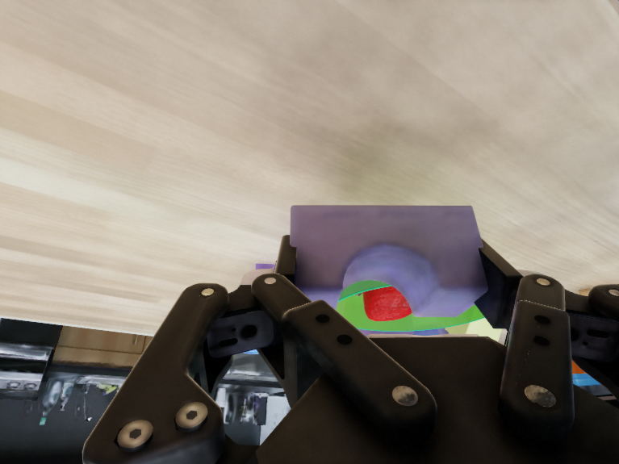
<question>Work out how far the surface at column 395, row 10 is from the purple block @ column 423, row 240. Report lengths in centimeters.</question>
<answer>8.2 cm</answer>
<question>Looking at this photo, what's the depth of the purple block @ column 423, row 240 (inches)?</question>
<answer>5.7 in</answer>
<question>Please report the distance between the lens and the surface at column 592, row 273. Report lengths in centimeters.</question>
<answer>32.8 cm</answer>
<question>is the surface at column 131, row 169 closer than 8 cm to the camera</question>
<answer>no</answer>
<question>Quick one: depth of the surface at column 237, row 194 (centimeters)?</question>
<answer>21.7 cm</answer>
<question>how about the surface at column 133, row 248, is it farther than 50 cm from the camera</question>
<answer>no</answer>
